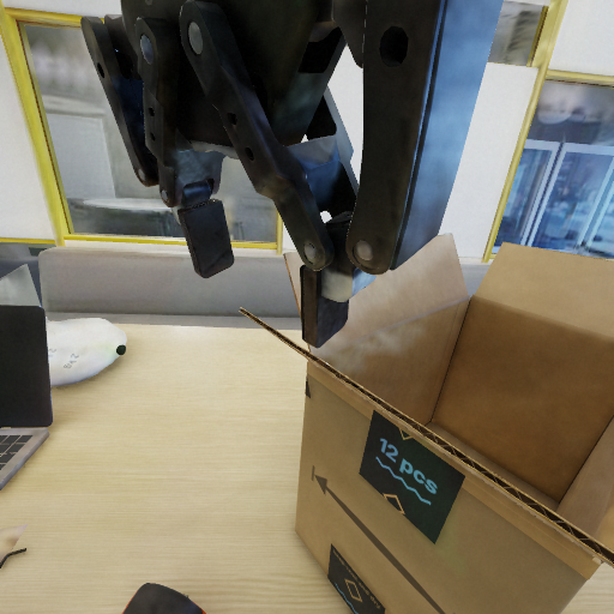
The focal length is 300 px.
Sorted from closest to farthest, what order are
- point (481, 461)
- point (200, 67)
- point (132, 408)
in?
point (200, 67)
point (481, 461)
point (132, 408)

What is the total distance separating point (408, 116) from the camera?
51 millimetres

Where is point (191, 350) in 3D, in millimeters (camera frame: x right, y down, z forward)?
(-295, 112, 754)

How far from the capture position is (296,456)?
486mm

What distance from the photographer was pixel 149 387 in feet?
2.02

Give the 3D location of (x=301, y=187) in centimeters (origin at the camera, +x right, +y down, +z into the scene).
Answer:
(-0.1, -3.2, 7.8)

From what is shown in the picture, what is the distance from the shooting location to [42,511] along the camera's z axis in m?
0.38

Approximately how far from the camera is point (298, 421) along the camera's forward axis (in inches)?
21.89

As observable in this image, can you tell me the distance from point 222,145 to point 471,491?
22.1cm

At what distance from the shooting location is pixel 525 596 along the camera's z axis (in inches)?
6.55

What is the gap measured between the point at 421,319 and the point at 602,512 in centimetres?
24.3

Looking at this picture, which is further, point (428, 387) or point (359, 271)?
point (428, 387)

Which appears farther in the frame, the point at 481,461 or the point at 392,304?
the point at 481,461

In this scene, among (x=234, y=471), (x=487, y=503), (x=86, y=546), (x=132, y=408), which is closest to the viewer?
(x=487, y=503)

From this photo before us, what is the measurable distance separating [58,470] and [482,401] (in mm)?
665

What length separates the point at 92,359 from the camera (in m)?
0.64

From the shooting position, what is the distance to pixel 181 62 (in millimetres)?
87

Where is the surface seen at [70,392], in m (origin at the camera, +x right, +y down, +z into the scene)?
(-0.470, 0.170, 0.586)

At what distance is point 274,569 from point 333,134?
44.0cm

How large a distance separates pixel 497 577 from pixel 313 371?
17.7 centimetres

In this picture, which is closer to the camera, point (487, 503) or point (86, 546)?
point (487, 503)

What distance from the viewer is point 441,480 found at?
191 millimetres

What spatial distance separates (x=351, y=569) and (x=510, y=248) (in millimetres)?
473
